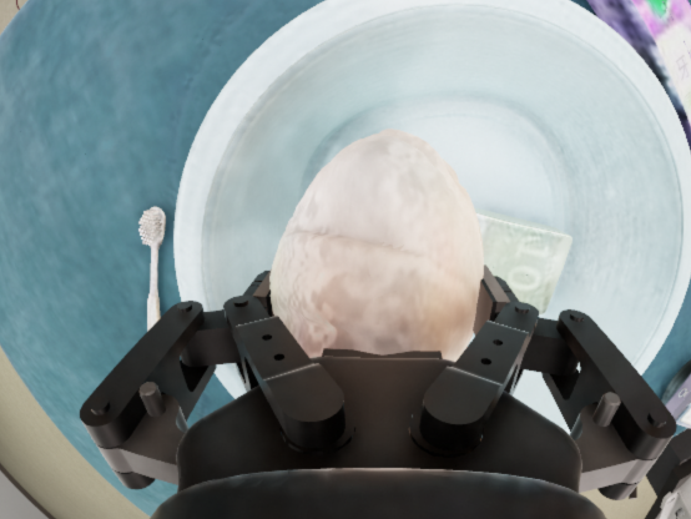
The range from the camera to pixel 127,172 is 220 mm.
Comparing pixel 619,97 with the white toothbrush at 151,221, the object at greater depth is the white toothbrush at 151,221.
Along the camera's viewing axis, pixel 591,447 is 58 mm out.
The picture puts pixel 609,268 at a depth of 174 mm.
The camera is separated from pixel 408,344 by 102 mm.
